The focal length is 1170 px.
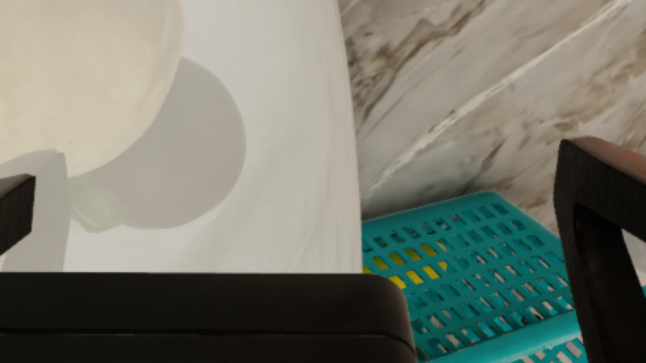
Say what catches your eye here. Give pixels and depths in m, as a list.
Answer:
- teal plastic basket (484, 224): 0.611 m

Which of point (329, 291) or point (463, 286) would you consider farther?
point (463, 286)

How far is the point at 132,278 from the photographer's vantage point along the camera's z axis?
0.11m

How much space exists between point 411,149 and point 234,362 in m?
0.47

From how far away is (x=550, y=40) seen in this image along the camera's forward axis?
21.66 inches

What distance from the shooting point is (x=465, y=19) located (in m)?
0.49

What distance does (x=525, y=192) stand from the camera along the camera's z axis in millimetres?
685

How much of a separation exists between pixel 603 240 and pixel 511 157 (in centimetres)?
45.5

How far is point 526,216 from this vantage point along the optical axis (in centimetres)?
62.8

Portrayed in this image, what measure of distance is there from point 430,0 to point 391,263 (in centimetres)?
14.7

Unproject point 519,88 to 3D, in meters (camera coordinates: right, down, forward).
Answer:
(0.095, -0.045, 0.573)

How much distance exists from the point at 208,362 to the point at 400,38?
0.39 metres

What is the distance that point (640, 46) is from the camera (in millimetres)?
609

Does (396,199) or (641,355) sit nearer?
(641,355)

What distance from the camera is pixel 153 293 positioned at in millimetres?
108

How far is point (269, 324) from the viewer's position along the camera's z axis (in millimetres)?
105

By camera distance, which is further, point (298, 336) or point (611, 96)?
point (611, 96)

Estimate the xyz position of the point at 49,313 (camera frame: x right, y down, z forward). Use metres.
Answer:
(-0.025, 0.012, 0.105)
